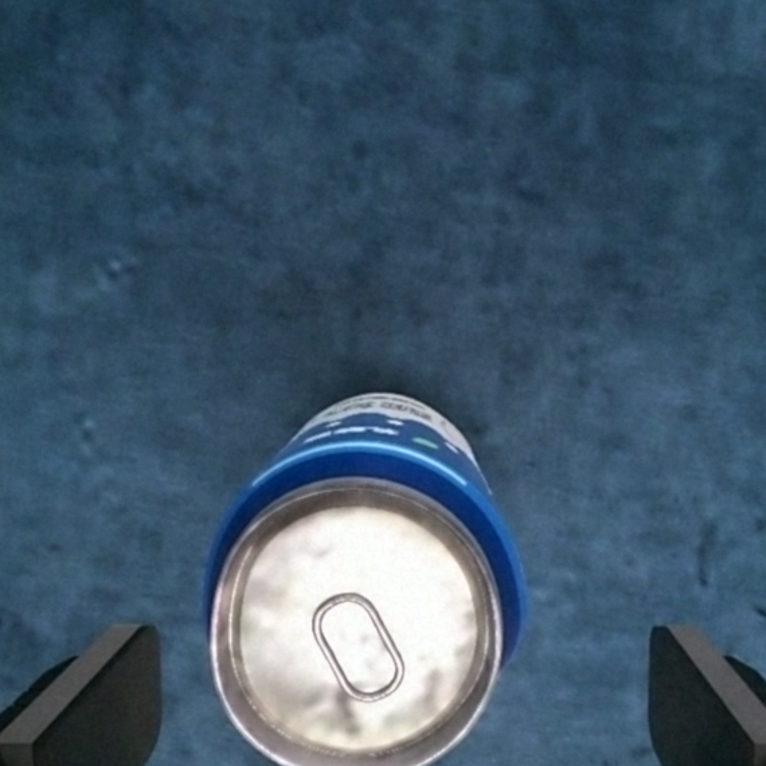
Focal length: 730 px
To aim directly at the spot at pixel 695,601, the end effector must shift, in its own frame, down.
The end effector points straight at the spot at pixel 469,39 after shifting 1.7 cm right and 15.0 cm up.
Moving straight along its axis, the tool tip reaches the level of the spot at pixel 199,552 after 11.2 cm.
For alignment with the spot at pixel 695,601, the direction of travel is right.
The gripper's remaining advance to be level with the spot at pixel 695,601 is 11.4 cm.
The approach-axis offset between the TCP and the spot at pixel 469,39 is 11.3 cm.
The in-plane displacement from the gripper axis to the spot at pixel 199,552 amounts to 7.4 cm left and 1.8 cm down.
